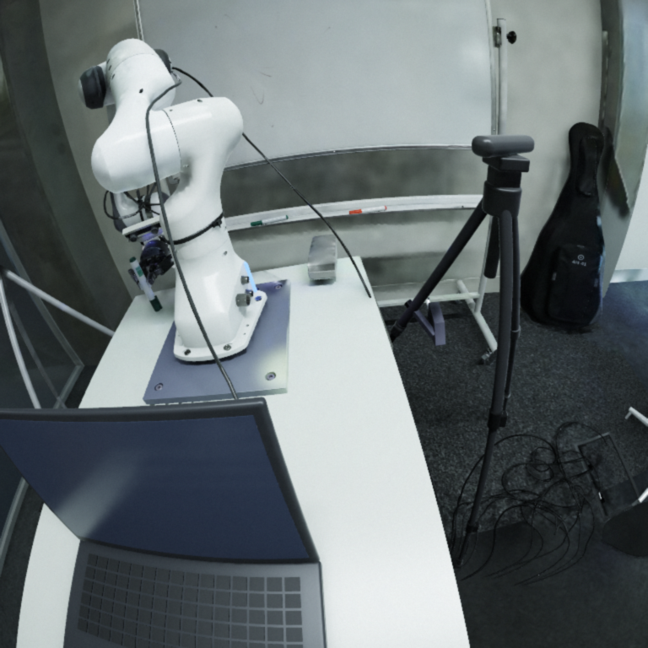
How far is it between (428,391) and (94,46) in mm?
2121

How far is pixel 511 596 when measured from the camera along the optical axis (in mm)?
656

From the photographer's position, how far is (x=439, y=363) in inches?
56.26

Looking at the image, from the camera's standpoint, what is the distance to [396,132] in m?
0.97

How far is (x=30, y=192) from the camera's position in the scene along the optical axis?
3.218ft

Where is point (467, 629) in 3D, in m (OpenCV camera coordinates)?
(0.416, 0.884, 0.613)

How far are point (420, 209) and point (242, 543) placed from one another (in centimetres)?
110.6

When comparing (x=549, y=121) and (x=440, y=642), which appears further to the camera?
(x=549, y=121)

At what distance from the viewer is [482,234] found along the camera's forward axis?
1543mm

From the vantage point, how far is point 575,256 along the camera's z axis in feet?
4.15

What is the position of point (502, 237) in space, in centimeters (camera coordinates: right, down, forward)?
(27.9, -13.5, 46.0)

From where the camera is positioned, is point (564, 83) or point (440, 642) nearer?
point (440, 642)

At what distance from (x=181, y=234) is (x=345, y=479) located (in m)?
0.43

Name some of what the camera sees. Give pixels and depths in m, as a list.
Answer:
- guitar bag (572,235): 1.252 m
- grey whiteboard eraser (325,256): 0.687 m

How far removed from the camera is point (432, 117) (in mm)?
933

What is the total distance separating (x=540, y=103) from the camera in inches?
42.33

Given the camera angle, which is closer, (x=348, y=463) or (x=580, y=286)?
(x=348, y=463)

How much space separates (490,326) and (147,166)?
5.317 ft
